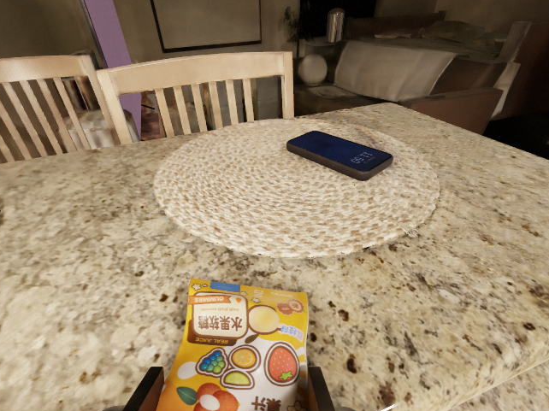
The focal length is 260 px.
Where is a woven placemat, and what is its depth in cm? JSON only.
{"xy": [262, 214], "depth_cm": 29.1}
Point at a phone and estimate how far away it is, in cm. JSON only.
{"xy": [342, 157], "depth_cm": 36.0}
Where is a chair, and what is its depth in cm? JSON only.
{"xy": [150, 79], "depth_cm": 63.1}
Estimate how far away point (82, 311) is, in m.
0.210
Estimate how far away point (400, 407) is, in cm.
15.3
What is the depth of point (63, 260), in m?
0.255
